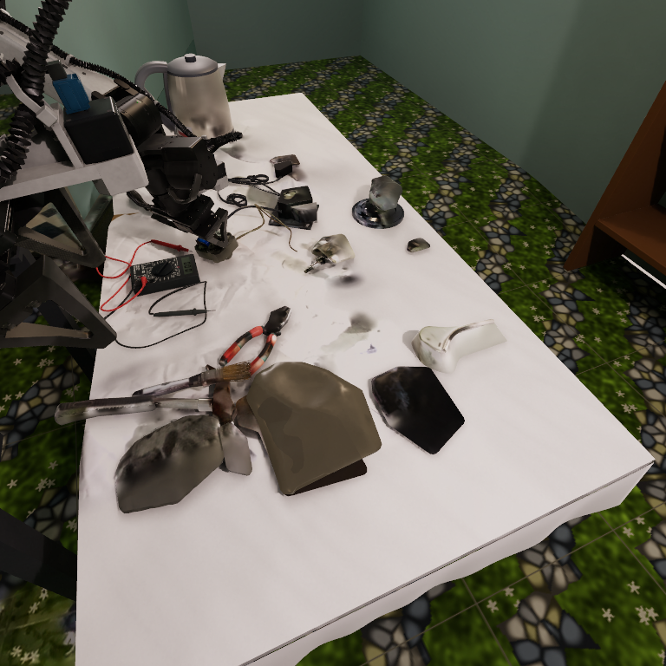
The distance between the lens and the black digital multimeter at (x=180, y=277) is 0.793 m.
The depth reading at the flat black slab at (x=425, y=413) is 0.623 m.
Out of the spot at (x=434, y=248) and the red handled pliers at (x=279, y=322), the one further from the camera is the spot at (x=434, y=248).
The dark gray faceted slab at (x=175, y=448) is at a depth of 0.568 m.
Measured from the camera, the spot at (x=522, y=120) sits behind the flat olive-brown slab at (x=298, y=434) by 1.447 m.
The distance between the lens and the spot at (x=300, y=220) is 0.947 m.
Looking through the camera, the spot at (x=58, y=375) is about 1.279 m away.
